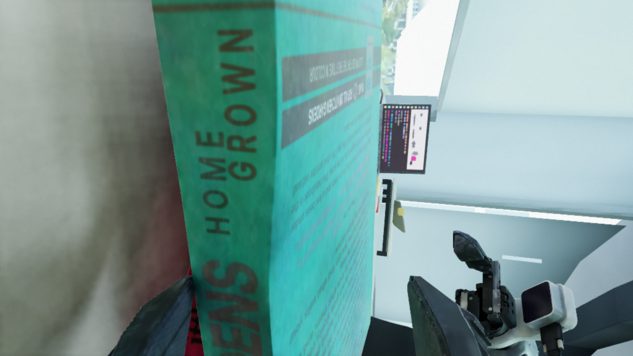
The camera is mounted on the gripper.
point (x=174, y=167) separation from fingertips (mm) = 65
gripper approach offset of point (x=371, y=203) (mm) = 115
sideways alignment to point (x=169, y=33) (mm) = 30 to the left
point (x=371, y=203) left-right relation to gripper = right
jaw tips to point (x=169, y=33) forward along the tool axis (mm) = 17
